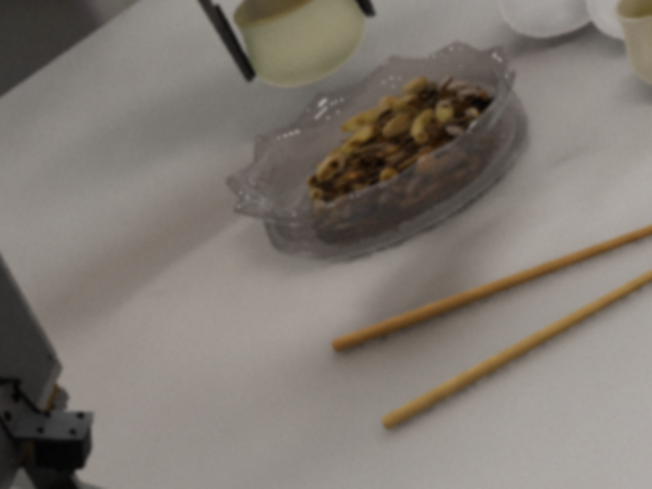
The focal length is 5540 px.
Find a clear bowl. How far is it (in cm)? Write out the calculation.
Pixel: (349, 232)
Opposite edges: (255, 217), (512, 89)
Apparent size = sqrt((512 - 255)**2 + (217 - 89)**2) = 287 px
Actual size ~ 16.7 cm
Depth = focal length * actual size / apparent size = 5540 * 16.7 / 287 = 322.4 cm
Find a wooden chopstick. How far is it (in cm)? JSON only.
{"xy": [450, 301], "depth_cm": 308.5}
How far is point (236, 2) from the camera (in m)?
3.699
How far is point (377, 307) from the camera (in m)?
3.141
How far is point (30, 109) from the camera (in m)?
3.694
